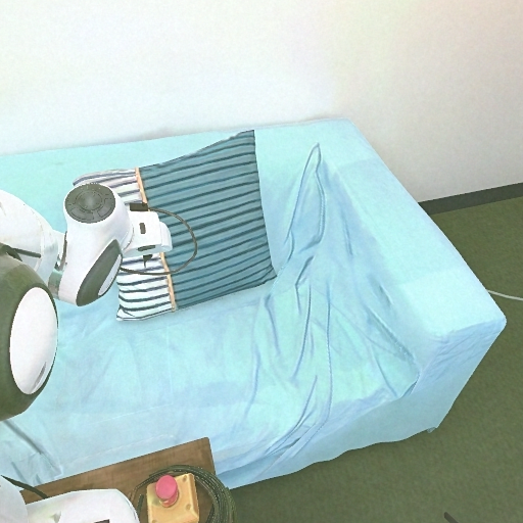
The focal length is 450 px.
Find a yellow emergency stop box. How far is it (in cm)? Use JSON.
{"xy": [168, 497], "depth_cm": 72.8}
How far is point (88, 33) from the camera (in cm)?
122.7
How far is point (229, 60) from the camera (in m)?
1.397
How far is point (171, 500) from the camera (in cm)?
73.3
